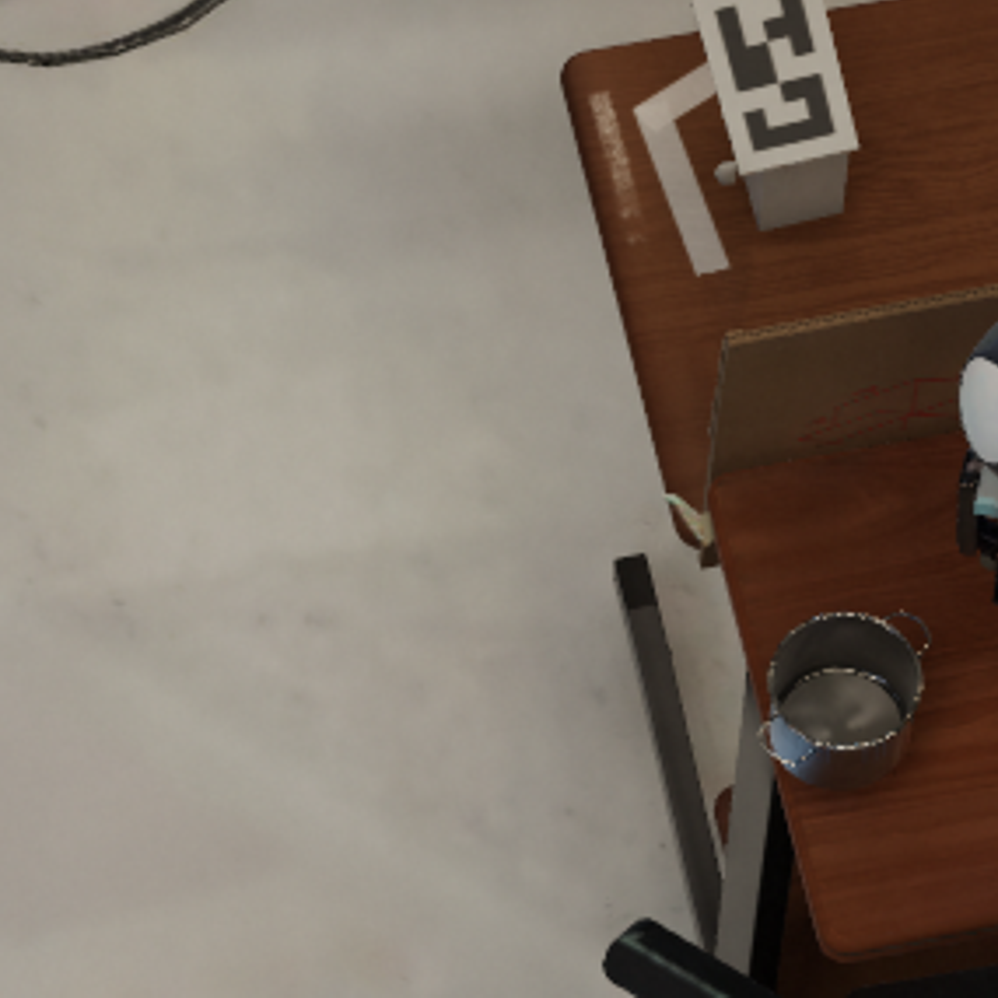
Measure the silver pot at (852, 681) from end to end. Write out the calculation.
Actual size: about 11.2 cm
Edge pixels: (826, 787), (857, 612)
Size in pixels = sqrt((857 - 826)^2 + (787 - 612)^2) = 178 px
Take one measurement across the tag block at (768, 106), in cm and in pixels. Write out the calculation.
Actual size: about 8.6 cm
Edge pixels: (721, 113), (847, 95)
Size in pixels = sqrt((847 - 721)^2 + (113 - 95)^2) = 127 px
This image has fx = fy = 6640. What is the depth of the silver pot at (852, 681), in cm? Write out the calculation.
Distance from the camera = focal length * actual size / size in pixels = 6640 * 11.2 / 178 = 417.8 cm
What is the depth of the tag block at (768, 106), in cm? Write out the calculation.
Distance from the camera = focal length * actual size / size in pixels = 6640 * 8.6 / 127 = 449.6 cm
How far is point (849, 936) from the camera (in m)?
4.153
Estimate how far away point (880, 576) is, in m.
4.279
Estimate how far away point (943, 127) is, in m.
4.590
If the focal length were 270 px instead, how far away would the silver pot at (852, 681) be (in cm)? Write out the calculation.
Distance from the camera = focal length * actual size / size in pixels = 270 * 11.2 / 178 = 17.0 cm
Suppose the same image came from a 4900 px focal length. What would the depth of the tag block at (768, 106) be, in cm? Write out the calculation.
Distance from the camera = focal length * actual size / size in pixels = 4900 * 8.6 / 127 = 331.8 cm
